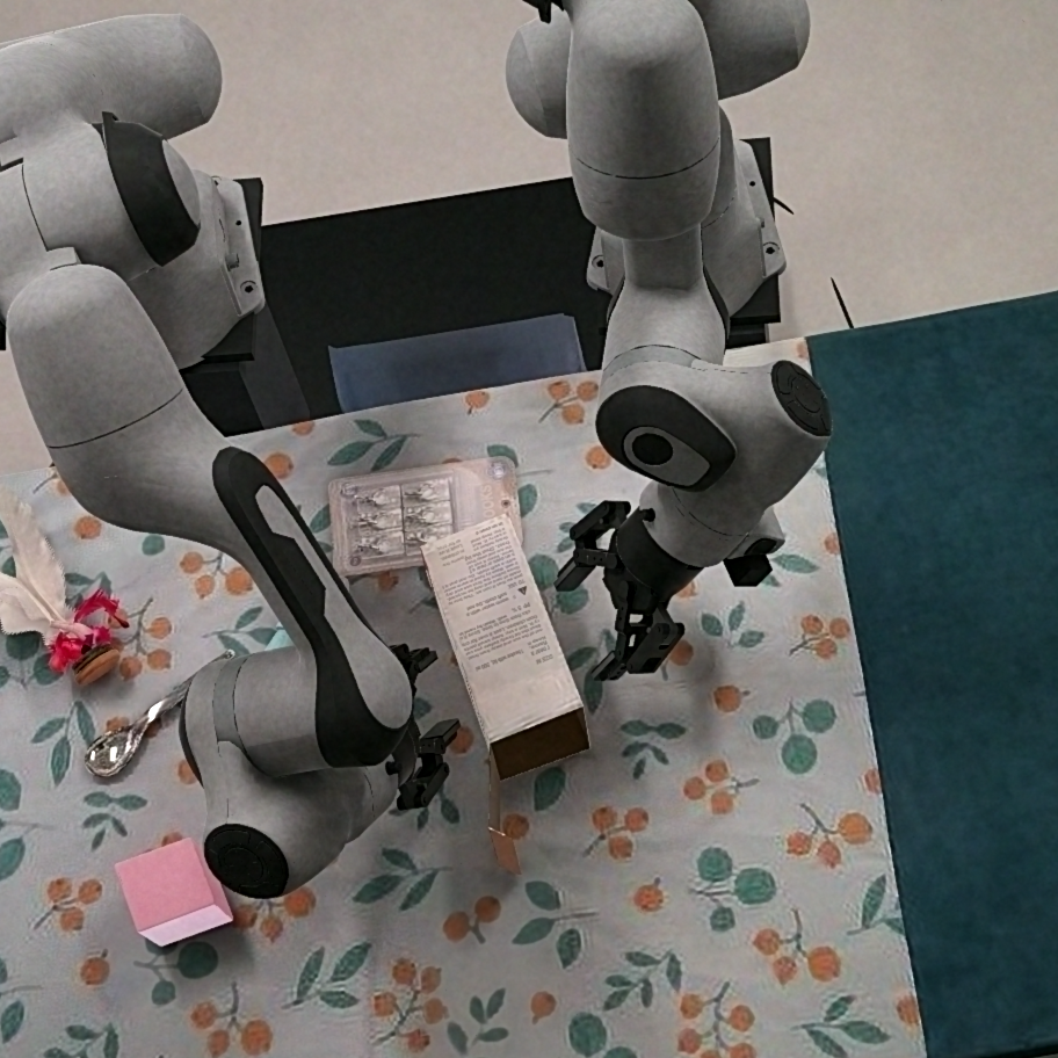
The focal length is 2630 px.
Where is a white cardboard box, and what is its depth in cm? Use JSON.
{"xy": [523, 694], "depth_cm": 220.4}
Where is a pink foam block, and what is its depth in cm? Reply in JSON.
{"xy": [179, 899], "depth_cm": 218.9}
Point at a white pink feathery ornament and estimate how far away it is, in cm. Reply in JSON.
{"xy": [37, 572], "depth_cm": 234.5}
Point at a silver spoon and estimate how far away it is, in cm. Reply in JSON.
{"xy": [102, 765], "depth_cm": 232.2}
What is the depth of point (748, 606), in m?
2.32
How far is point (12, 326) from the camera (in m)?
1.86
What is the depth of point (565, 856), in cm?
223.5
